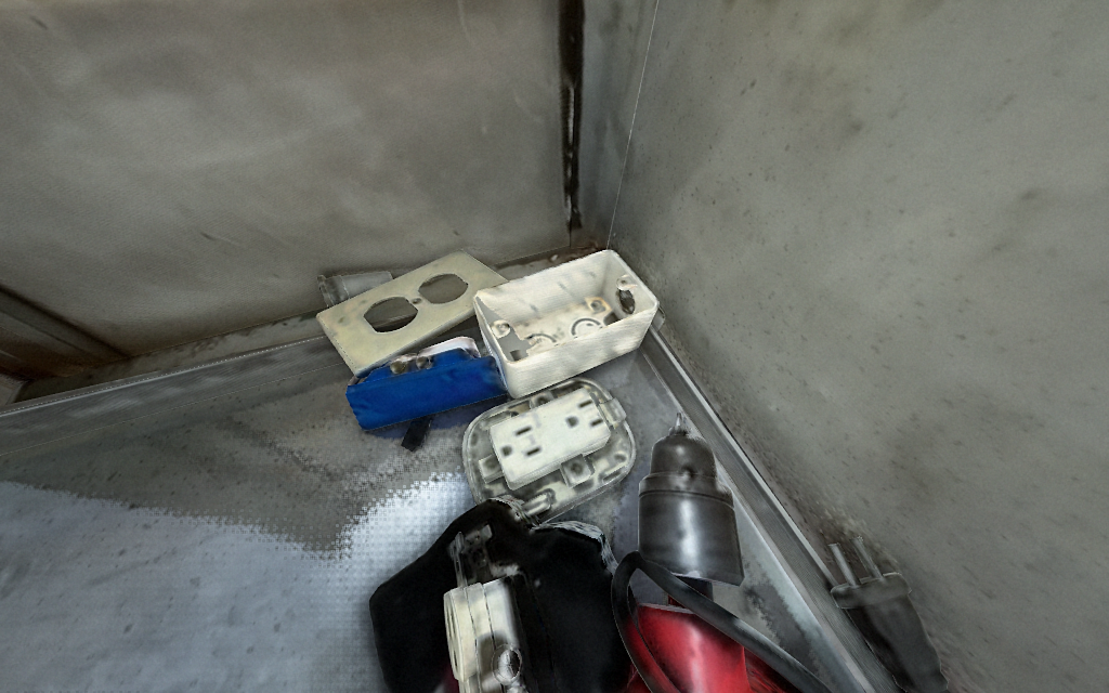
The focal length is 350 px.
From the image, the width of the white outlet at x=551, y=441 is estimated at 10.0 centimetres.
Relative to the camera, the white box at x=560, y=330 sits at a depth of 25.7 centimetres.
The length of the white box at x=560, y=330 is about 11.0 centimetres.
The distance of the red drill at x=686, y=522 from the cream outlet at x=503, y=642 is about 8.3 centimetres.
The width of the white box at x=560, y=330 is 7.3 centimetres.
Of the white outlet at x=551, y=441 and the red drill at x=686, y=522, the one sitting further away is the white outlet.
